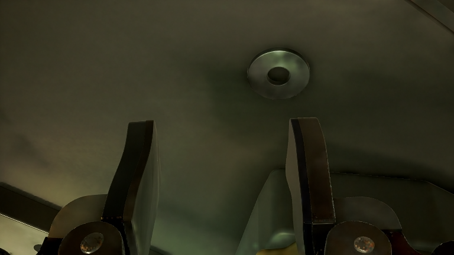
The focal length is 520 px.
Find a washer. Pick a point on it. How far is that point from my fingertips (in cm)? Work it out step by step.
Where the fingertips would meet: pixel (224, 146), depth ≈ 14.2 cm
Washer: pixel (290, 88), depth ≈ 16.2 cm
Ahead = object depth - fingertip depth = 16.2 - 14.2 = 2.0 cm
Right of the fingertips ≈ 2.1 cm
Down from the fingertips ≈ -1.7 cm
Total distance = √(ahead² + right² + down²) = √(2.0² + 2.1² + (-1.7)²) = 3.4 cm
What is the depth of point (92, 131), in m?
0.182
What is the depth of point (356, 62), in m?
0.157
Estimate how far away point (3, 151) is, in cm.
19.1
